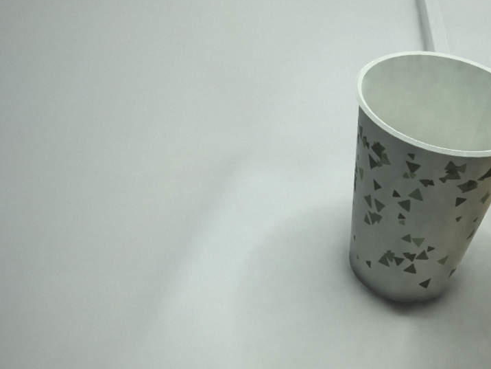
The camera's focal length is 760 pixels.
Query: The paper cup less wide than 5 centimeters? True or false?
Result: false
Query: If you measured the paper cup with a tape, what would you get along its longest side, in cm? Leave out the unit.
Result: 12.7
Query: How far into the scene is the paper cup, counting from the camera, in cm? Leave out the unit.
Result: 40.0
